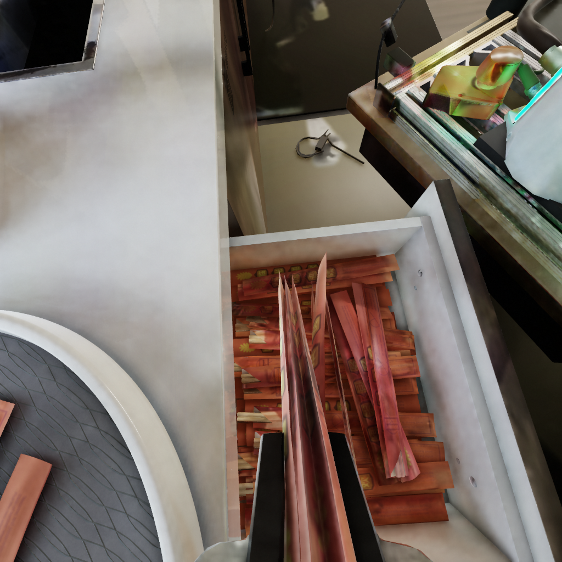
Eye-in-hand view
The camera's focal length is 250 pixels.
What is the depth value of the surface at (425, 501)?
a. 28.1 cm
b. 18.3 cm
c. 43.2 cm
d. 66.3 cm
a
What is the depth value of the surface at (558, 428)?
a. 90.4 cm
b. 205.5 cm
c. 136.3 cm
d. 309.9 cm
a
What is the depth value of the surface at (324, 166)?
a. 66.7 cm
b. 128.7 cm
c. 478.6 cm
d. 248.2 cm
b
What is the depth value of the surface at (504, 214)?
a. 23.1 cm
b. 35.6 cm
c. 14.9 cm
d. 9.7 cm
b
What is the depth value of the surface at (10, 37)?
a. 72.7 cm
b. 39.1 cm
b
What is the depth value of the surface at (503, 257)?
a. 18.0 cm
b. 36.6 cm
b
